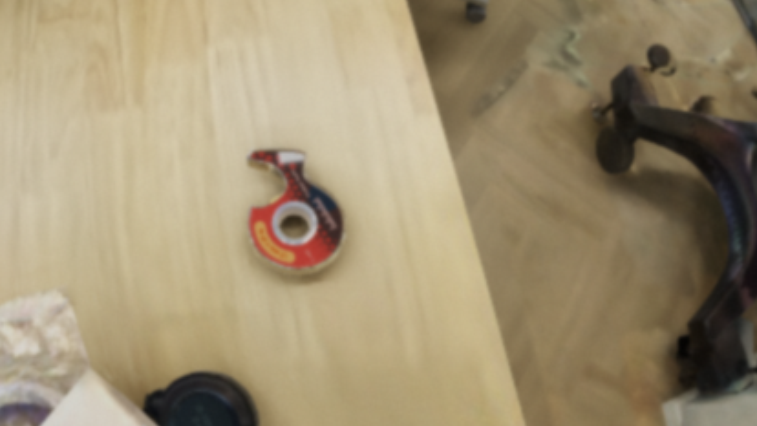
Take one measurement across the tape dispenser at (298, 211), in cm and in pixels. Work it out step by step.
Actual size ≈ 6.2 cm
Edge pixels: (248, 211), (343, 211)
Size in the image = 343 - 248 = 95 px
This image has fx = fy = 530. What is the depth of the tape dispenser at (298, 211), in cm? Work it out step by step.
Depth = focal length × actual size / size in the image = 530 × 6.2 / 95 = 34.6 cm
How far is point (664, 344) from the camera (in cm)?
116.2
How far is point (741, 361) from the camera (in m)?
0.956
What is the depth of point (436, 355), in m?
0.339
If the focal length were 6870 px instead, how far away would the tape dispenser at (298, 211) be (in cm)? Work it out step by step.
Depth = focal length × actual size / size in the image = 6870 × 6.2 / 95 = 448.4 cm
